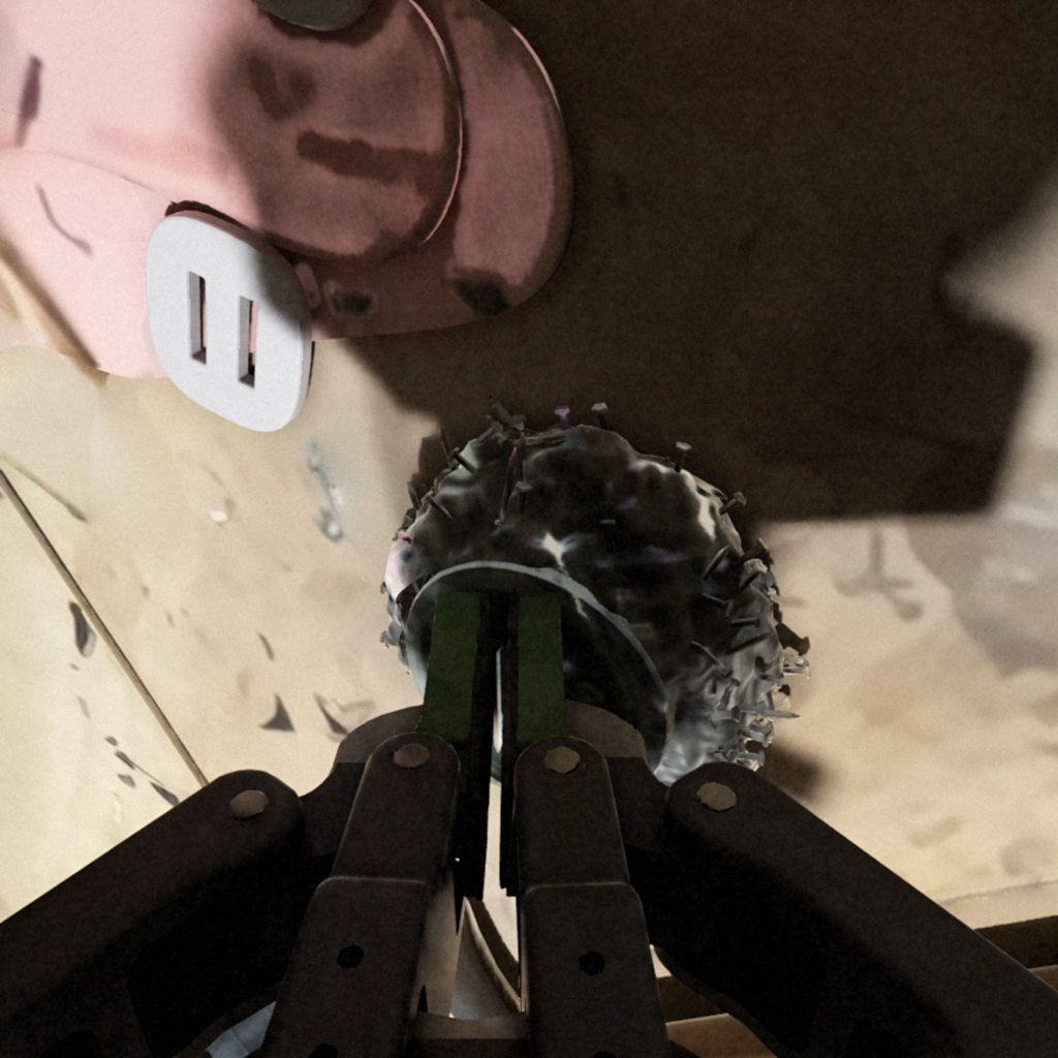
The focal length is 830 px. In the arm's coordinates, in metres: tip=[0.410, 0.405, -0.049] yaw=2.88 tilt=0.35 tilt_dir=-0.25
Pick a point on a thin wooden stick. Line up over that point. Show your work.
Thin wooden stick: at (35, 532)
Where the gripper would land: (507, 634)
Offset right in the picture ≈ -0.180 m
Offset up in the picture ≈ -0.035 m (measured parallel to the ground, though from here the point appears above the landing spot)
Picture right, in the arm's axes = (cos(yaw), sin(yaw)) = (cos(2.88), sin(2.88)) = (-0.966, 0.259)
Picture up, in the arm's axes = (-sin(yaw), cos(yaw)) = (-0.259, -0.966)
Move = offset right × picture right + offset up × picture up = -0.180 × (-0.966, 0.259) + (-0.035) × (-0.259, -0.966) = (0.183, -0.013) m
Target = tip + move = (0.410, 0.405) + (0.183, -0.013) = (0.593, 0.392) m
Distance to move = √(0.183² + (-0.013)²) = 0.183 m
Lined up to begin with (within 0.02 m)? 0.183 ≥ 0.02, so no
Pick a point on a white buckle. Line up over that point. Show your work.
White buckle: at (219, 253)
Where the gripper would land: (507, 634)
Offset right in the picture ≈ -0.074 m
Offset up in the picture ≈ 0.059 m
Picture right, in the arm's axes = (cos(yaw), sin(yaw)) = (cos(2.88), sin(2.88)) = (-0.966, 0.259)
Picture up, in the arm's axes = (-sin(yaw), cos(yaw)) = (-0.259, -0.966)
Move = offset right × picture right + offset up × picture up = -0.074 × (-0.966, 0.259) + 0.059 × (-0.259, -0.966) = (0.056, -0.076) m
Target = tip + move = (0.410, 0.405) + (0.056, -0.076) = (0.466, 0.329) m
Distance to move = √(0.056² + (-0.076)²) = 0.094 m
Lined up to begin with (within 0.02 m)? 0.094 ≥ 0.02, so no
